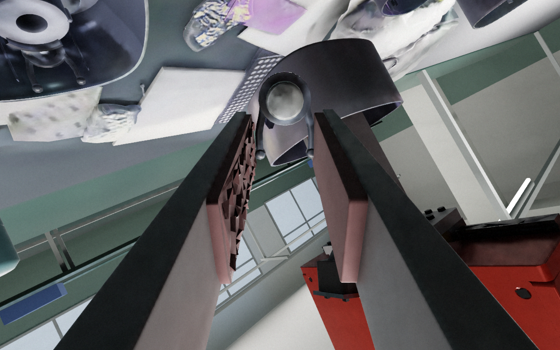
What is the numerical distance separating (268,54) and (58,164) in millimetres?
426

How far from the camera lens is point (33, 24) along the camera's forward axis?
0.105m

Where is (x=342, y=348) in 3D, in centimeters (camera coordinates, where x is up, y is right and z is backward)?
(-13.4, 4.9, -21.0)

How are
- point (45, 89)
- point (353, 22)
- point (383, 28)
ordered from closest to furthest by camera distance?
point (45, 89), point (353, 22), point (383, 28)

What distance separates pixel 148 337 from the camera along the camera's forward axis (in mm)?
25

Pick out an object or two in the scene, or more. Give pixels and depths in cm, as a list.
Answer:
- white flat box (187, 110): 53.0 cm
- small crumpled clear bag (194, 33): 33.1 cm

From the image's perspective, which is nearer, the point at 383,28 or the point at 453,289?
the point at 453,289

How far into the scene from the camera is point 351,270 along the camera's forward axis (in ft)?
0.163

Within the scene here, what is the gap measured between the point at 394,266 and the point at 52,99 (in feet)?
1.353

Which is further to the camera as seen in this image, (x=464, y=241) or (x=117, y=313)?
(x=464, y=241)

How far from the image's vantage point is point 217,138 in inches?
2.65

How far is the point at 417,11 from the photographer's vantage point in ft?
1.537

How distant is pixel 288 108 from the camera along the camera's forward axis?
8.4cm

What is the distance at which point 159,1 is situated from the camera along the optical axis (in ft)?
0.907

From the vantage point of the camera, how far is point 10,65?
125mm

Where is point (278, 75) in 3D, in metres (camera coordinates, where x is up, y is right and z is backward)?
(0.031, 0.000, -0.084)

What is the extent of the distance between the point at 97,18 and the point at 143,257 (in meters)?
0.169

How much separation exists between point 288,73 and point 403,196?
0.186 feet
